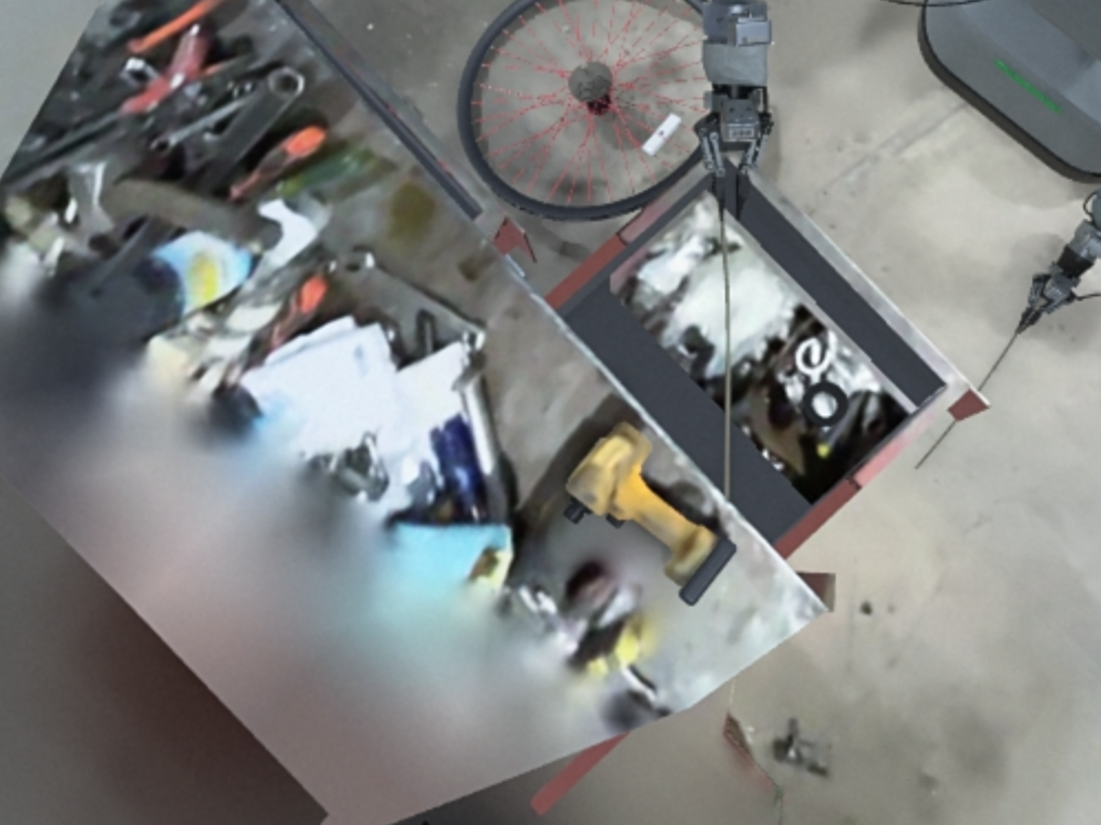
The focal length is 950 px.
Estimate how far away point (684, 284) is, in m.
1.259
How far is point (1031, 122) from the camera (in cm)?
193.1
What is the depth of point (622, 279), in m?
1.261
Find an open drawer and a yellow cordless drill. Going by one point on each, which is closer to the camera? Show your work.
Open drawer: at (805, 341), depth ≈ 124.9 cm
Yellow cordless drill: at (695, 554), depth ≈ 103.7 cm
Depths: 103.7 < 124.9
Closer to the camera: yellow cordless drill
